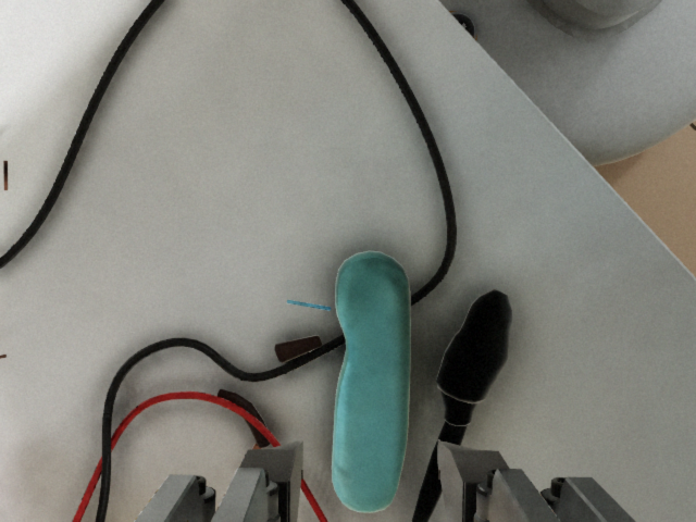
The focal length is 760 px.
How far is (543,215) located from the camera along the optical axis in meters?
0.27

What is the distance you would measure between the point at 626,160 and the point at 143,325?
999 millimetres

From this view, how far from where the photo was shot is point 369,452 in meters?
0.26

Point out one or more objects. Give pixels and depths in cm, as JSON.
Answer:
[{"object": "dark brown cylinder", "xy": [303, 347], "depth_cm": 27.3}, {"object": "teal handle", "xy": [360, 314], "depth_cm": 25.4}]

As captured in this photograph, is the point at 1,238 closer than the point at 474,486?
No

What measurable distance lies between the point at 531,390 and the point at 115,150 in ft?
0.57

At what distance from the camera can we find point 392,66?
25.7 cm

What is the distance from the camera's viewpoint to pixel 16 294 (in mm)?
276

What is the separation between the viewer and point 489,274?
27.4cm

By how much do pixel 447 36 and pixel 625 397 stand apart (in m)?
0.15

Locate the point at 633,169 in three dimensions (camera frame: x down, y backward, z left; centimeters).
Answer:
(-13.8, -113.2, -42.8)

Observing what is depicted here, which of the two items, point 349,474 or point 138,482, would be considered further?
point 138,482

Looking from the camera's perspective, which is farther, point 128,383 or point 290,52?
point 128,383

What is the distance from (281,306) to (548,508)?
6.34 inches

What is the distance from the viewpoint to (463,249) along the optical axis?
0.27 metres

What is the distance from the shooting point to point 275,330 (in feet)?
0.91

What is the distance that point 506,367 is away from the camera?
28.1cm

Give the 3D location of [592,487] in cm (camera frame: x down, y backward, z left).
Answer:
(4.2, -13.9, -4.5)
